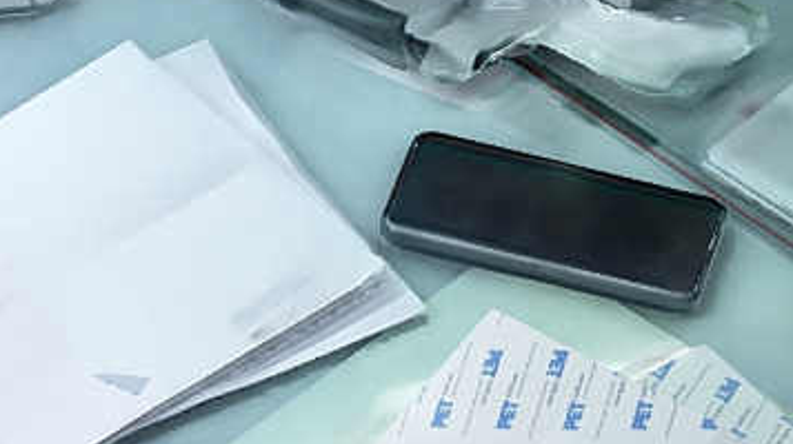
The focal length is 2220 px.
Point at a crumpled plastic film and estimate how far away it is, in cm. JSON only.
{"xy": [676, 47], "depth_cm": 116.4}
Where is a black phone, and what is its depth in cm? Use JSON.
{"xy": [627, 216], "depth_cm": 108.8}
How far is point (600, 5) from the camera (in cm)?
119.6
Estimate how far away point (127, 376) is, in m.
1.01
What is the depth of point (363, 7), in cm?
116.7
